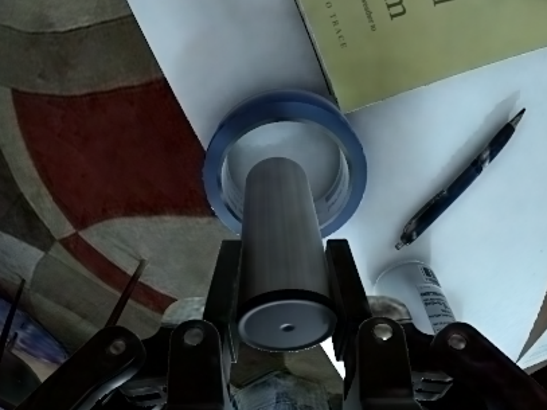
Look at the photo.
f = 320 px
> How much is the width of the dark cylinder @ (293,253)? Round it.
1 inch.
> How far is the dark cylinder @ (293,253) away from the blue pen @ (411,233)? Round it.
6 inches.
